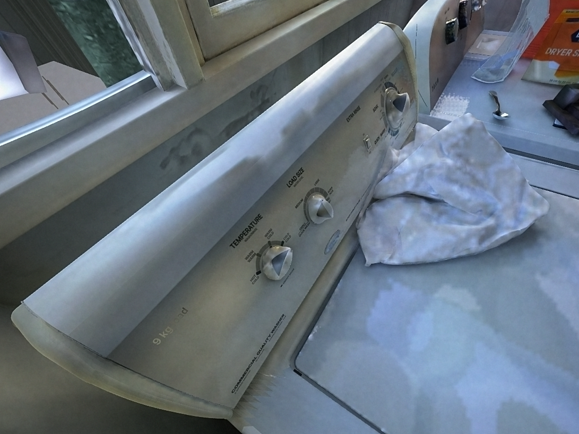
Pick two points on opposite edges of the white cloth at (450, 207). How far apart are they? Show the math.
Real size ≈ 21.7 cm
Edge pixels: (436, 130), (460, 256)
Apparent size = √((460 − 436)² + (256 − 130)²) = 128 px
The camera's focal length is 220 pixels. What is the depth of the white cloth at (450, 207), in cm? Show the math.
Depth = focal length × real size ÷ apparent size = 220 × 21.7 ÷ 128 = 37.3 cm
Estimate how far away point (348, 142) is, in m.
0.34
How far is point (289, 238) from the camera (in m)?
0.27
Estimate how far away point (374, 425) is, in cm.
25.6
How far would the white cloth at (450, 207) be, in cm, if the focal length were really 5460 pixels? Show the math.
Depth = focal length × real size ÷ apparent size = 5460 × 21.7 ÷ 128 = 925.6 cm
